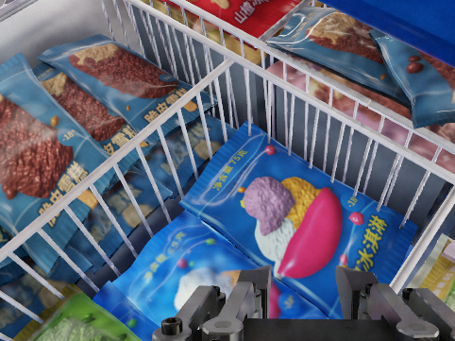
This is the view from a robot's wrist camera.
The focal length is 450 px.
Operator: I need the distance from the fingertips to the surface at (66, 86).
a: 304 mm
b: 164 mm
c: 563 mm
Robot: a
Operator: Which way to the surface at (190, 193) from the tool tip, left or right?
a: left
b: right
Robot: a
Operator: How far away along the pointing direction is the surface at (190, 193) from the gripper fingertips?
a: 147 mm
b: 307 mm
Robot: a
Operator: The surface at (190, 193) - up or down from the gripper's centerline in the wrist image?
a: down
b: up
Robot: b
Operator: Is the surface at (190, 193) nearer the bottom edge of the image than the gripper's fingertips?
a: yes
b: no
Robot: b
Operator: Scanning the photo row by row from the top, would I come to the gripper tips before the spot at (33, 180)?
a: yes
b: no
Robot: b
